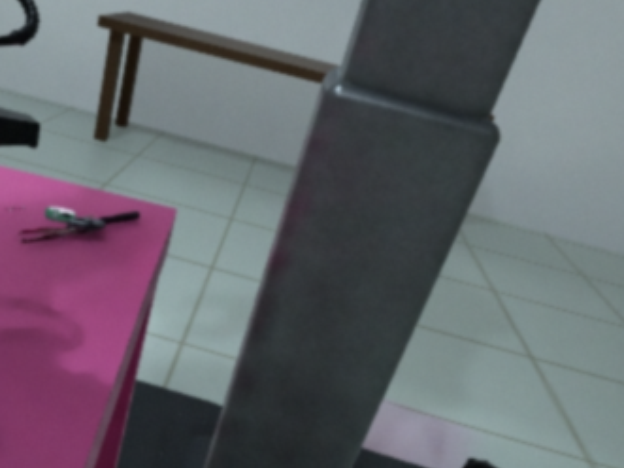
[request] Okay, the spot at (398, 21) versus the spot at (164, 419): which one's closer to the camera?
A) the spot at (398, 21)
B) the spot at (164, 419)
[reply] A)
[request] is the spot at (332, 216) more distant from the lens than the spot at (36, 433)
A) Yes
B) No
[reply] A)
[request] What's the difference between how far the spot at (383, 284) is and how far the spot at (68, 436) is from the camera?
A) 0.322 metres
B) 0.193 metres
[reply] B)
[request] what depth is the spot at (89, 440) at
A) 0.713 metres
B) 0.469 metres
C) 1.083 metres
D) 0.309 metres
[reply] D)
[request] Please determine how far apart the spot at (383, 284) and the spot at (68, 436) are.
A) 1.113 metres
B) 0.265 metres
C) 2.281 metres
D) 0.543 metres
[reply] B)
